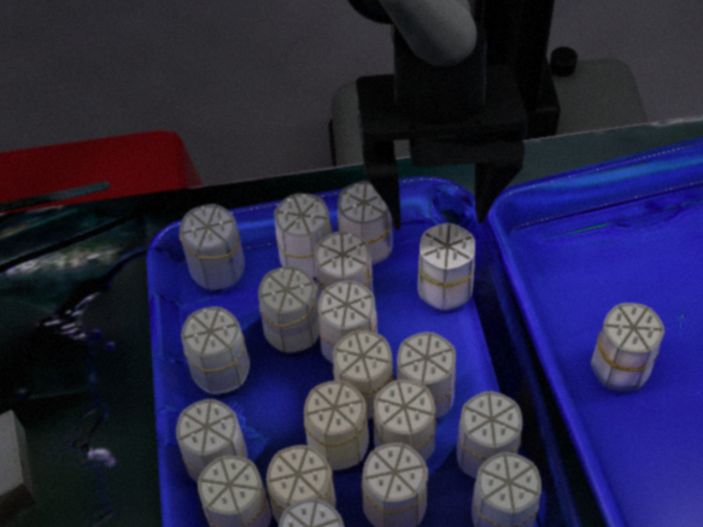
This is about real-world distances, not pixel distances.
- The spot at (334, 382) and the spot at (576, 276): distance? A rough figure will do. Say it as you would aloud.
- twenty-two centimetres
- Need depth of the spot at (334, 382) from the camera. A rough figure will do. Say it as you would aloud.
- seventy-one centimetres
- Which of the spot at (604, 285) and the spot at (240, 503) is at the front, depth-wise?
- the spot at (240, 503)
- How far away from the viewer does the spot at (392, 303) sit? A rough figure will do. Say it as you would aloud.
- eighty-one centimetres
- camera to the spot at (462, 117) distance pls
A rough figure will do. Say it as you would aloud.
- sixty-seven centimetres
- How far are the spot at (604, 285) and the spot at (240, 503) from each other? A rough figure will do. Say it as you would aloud.
- thirty-two centimetres
- If I'm looking through this camera, how far away is the spot at (576, 276)? A rough figure will do. Say it as you would aloud.
- eighty-two centimetres
